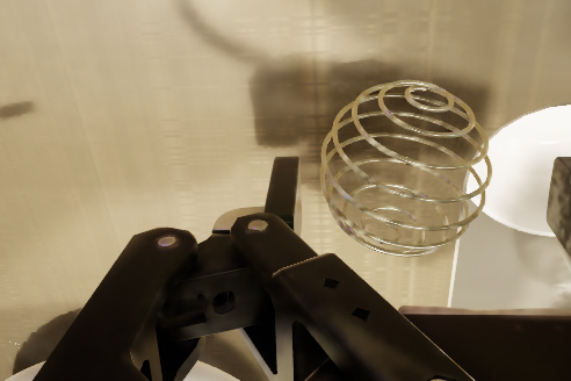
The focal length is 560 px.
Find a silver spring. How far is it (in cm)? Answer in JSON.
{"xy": [411, 83], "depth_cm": 16.9}
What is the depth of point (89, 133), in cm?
20.4
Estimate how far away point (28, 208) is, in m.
0.225
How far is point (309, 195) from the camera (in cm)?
21.6
